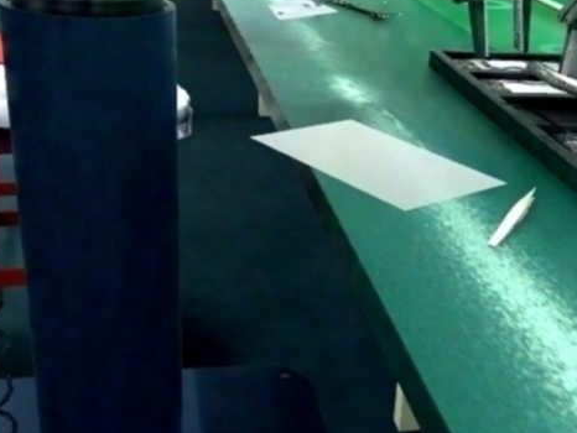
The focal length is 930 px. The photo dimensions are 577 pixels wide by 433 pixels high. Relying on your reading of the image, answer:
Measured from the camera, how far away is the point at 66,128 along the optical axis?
2.845ft

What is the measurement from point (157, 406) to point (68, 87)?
35.6cm

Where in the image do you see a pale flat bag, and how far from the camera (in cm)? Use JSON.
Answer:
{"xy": [344, 144], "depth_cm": 85.6}

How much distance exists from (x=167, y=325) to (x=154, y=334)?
0.02 metres

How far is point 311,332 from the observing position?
6.580ft

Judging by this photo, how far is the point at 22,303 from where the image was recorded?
2091mm

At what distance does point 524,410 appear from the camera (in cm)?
46.6

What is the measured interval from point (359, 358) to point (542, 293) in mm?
1341

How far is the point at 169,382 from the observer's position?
1016 millimetres

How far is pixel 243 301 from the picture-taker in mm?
2129

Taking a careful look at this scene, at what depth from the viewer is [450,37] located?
134.4cm

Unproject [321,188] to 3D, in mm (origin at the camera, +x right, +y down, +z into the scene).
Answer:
(27, -22, 755)

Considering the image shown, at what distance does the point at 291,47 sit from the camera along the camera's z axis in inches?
47.98

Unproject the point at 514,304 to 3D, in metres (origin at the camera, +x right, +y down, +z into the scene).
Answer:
(0.143, 0.056, 0.575)
